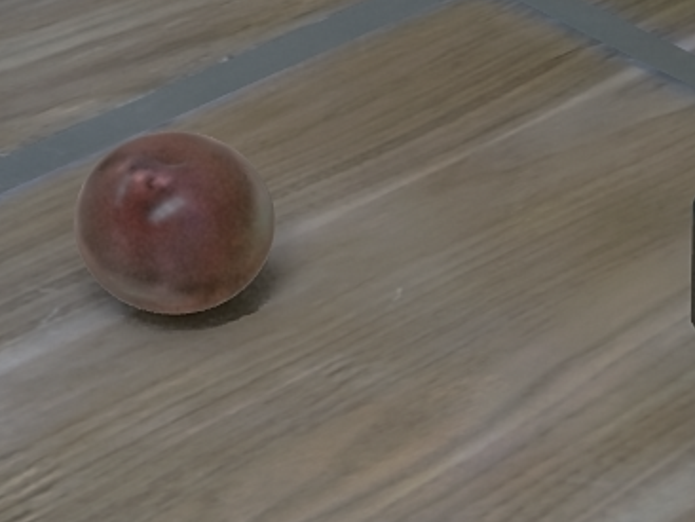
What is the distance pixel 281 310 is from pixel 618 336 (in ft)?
0.336

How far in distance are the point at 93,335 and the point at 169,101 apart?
0.141m

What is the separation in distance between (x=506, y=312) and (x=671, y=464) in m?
0.086

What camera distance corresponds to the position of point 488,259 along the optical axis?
32.76 inches

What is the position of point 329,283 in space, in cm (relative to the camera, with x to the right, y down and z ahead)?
(-0.6, 0.7, 81.9)

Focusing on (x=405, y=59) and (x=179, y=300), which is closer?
(x=179, y=300)

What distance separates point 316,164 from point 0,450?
0.593ft

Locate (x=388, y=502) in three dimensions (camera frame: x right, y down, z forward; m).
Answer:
(0.011, 0.067, 0.729)

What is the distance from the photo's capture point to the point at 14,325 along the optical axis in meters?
0.796

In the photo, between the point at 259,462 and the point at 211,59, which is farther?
the point at 211,59

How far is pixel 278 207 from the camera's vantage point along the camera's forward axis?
855 millimetres

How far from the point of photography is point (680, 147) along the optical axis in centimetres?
89.2

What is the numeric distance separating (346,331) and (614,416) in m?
0.088

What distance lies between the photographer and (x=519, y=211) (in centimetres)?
85.6

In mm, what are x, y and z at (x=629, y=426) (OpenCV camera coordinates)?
(81, 48, 761)

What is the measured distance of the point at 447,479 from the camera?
0.738 m

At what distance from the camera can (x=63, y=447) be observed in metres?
0.747

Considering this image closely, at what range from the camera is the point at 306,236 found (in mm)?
841

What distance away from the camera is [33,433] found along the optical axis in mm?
752

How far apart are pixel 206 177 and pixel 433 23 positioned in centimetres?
20.6

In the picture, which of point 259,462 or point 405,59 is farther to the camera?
point 405,59
